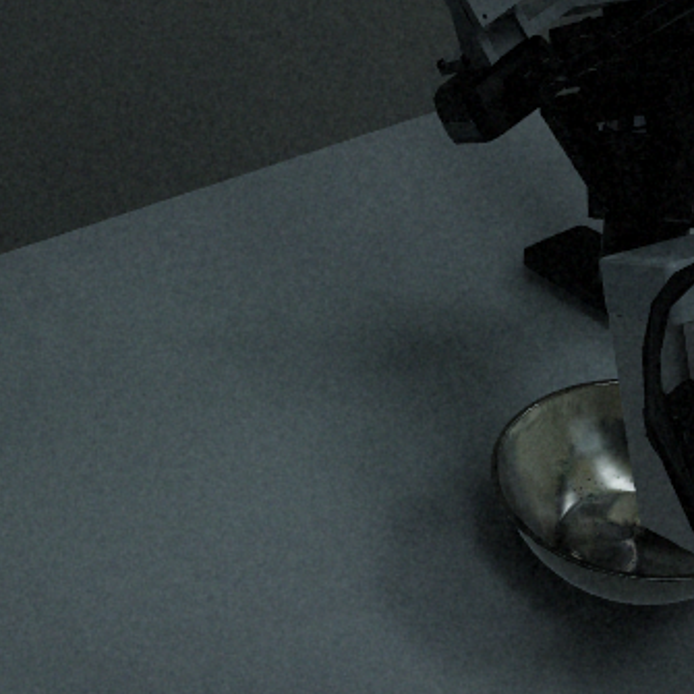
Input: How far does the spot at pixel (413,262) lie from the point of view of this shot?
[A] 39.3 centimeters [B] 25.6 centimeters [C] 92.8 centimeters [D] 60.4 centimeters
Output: C
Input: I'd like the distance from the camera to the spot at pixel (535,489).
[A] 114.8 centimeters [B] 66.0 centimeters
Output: B
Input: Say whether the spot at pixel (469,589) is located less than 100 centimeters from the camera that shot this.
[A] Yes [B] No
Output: A
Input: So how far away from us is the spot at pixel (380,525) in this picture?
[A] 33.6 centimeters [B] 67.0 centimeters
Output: B
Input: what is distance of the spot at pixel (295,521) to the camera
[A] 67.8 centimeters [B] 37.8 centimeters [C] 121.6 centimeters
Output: A
